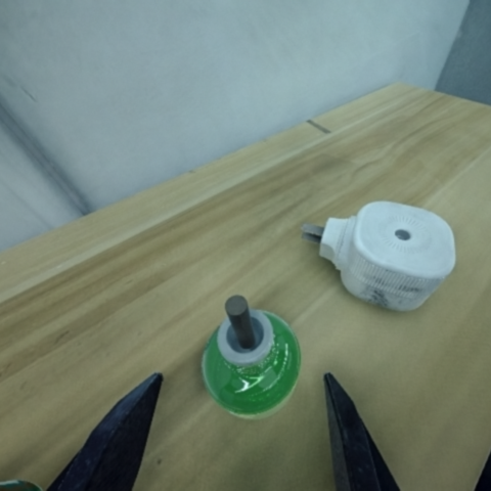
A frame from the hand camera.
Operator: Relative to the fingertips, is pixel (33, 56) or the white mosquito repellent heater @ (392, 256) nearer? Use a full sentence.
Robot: Between pixel (33, 56) and the white mosquito repellent heater @ (392, 256), the end effector is closest to the white mosquito repellent heater @ (392, 256).
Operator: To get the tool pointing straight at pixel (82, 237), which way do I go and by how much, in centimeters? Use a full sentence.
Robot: The horizontal and vertical correction to target pixel (82, 237) is 14.4 cm to the left and 1.3 cm up.
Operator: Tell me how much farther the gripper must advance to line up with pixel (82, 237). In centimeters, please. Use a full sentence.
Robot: Moving straight along its axis, the tool tip reaches the level of pixel (82, 237) after 11.0 cm.
